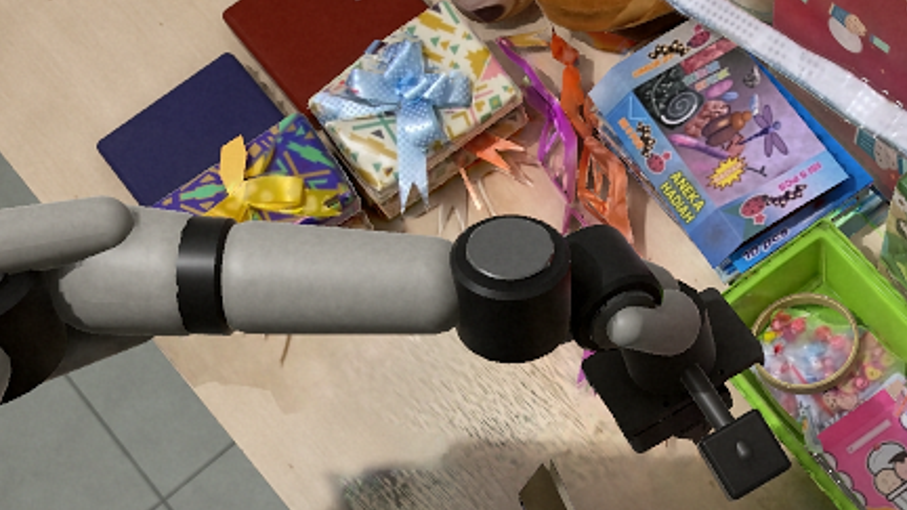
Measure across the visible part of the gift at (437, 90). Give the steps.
Actual span: about 15.0 cm
Opposite edges: (352, 166), (487, 47)
Span in the image = sqrt((487 - 352)^2 + (166 - 47)^2) = 180 px
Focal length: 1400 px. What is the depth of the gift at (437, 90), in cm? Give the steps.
Depth = focal length * actual span / span in the image = 1400 * 15.0 / 180 = 116.7 cm
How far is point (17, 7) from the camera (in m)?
1.326
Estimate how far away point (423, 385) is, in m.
1.176
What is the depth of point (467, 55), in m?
1.168
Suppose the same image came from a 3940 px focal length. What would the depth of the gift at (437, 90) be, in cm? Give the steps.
Depth = focal length * actual span / span in the image = 3940 * 15.0 / 180 = 328.3 cm
